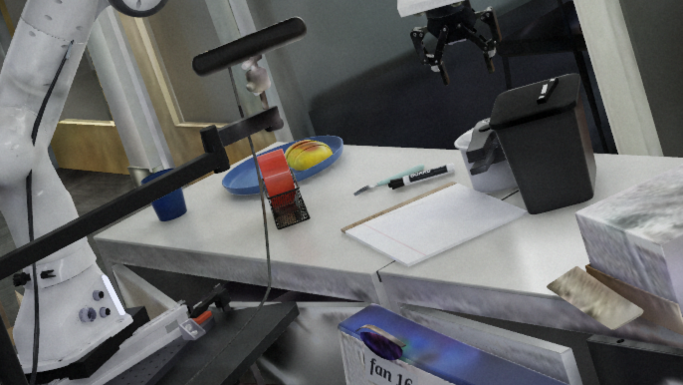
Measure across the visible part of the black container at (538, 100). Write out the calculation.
Real span ≈ 14.1 cm
Edge pixels: (491, 113), (579, 89)
Span in pixels = √((579 - 491)² + (113 - 89)²) = 91 px
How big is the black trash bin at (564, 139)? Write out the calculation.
Real span ≈ 14.8 cm
Edge pixels: (540, 118), (574, 204)
Span in pixels = √((574 - 540)² + (204 - 118)²) = 92 px
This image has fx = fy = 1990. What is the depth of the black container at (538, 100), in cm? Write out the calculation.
Depth = focal length · real span / span in pixels = 1990 · 14.1 / 91 = 308.3 cm
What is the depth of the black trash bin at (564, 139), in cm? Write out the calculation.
Depth = focal length · real span / span in pixels = 1990 · 14.8 / 92 = 320.1 cm
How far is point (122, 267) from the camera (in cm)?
383.1
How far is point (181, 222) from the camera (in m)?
3.75
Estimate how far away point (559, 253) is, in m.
2.91
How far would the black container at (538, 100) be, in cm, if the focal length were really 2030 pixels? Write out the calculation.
Depth = focal length · real span / span in pixels = 2030 · 14.1 / 91 = 314.5 cm
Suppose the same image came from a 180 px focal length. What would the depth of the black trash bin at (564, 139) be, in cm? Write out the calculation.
Depth = focal length · real span / span in pixels = 180 · 14.8 / 92 = 29.0 cm
